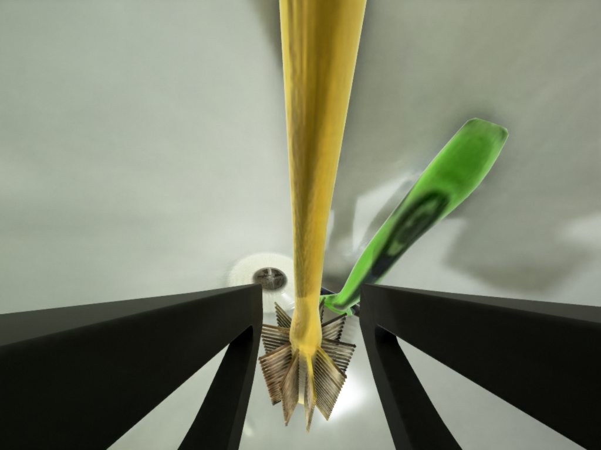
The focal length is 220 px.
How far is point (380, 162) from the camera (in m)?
0.078
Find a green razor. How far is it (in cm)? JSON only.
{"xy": [397, 238], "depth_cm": 7.3}
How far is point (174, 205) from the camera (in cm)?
8.4
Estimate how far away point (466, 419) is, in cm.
11.7
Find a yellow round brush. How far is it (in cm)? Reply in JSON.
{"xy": [325, 54], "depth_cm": 2.9}
